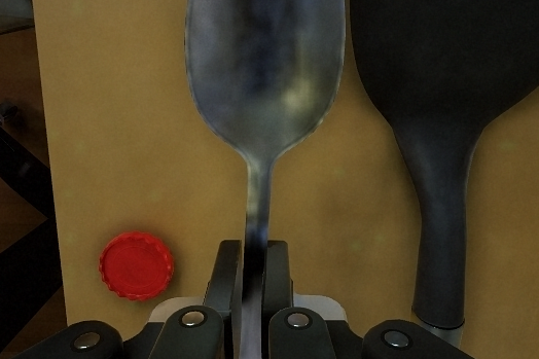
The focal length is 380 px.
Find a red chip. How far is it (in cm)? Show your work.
Position in the image: (121, 259)
Endpoints: (106, 245), (166, 286)
Size in the image = sqrt((166 - 106)**2 + (286 - 245)**2) = 73 px
Physical size ~ 3.2 cm
Distance from the camera = focal length * physical size / size in the image = 380 * 3.2 / 73 = 16.7 cm
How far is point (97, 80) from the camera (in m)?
0.154
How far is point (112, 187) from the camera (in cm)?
16.6
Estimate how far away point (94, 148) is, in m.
0.162
